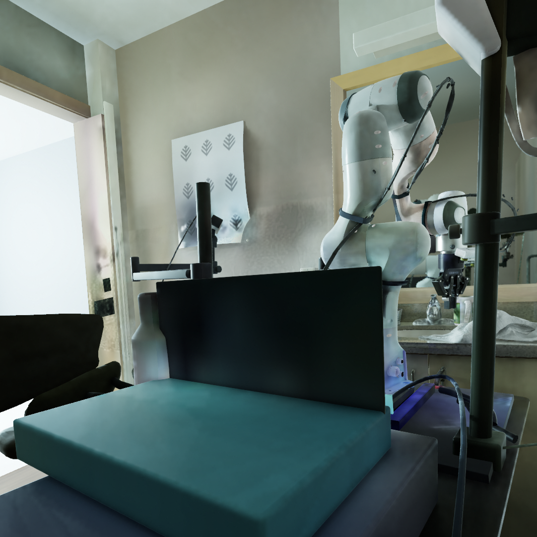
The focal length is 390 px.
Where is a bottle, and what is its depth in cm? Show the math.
Position in the image: (151, 338)
Opposite edges: (146, 292), (151, 380)
Size in pixels = sqrt((151 - 146)^2 + (380 - 292)^2) = 88 px
True size: about 15.7 cm
Distance from the camera = focal length * true size / size in pixels = 390 * 15.7 / 88 = 69.6 cm
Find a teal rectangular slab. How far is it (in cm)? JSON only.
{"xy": [183, 468], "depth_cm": 35.0}
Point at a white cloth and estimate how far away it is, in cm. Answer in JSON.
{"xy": [524, 333], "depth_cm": 111.8}
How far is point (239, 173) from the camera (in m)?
1.966
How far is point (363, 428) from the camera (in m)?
0.424
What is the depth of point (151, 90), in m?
2.200
